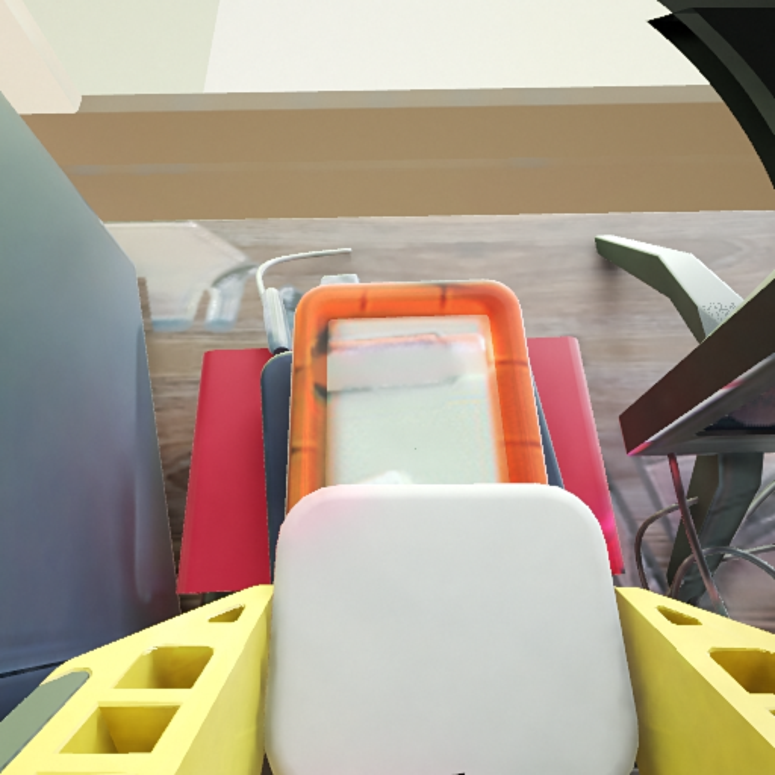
Q1. I need to line up with the black television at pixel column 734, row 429. How far sideways?
A1. 11.3 cm to the right

Q2. tcp to the black television along the approach axis, how far
A2. 8.2 cm

